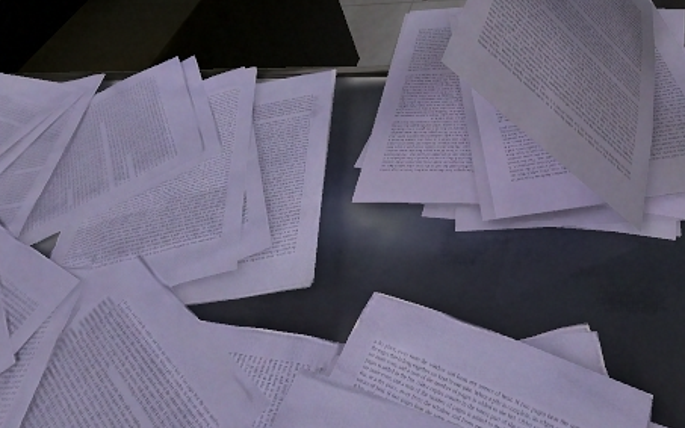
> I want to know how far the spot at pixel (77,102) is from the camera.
29.1 in.
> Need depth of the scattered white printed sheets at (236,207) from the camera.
21.1 in.
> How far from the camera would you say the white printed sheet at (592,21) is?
16.4 in.
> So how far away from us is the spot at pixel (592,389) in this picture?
12.8 in.
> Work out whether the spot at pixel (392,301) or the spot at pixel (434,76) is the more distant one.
The spot at pixel (434,76).
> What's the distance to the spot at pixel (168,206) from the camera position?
22.2 in.
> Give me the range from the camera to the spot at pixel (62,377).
19.1 in.
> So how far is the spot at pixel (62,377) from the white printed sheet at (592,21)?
21.4 in.
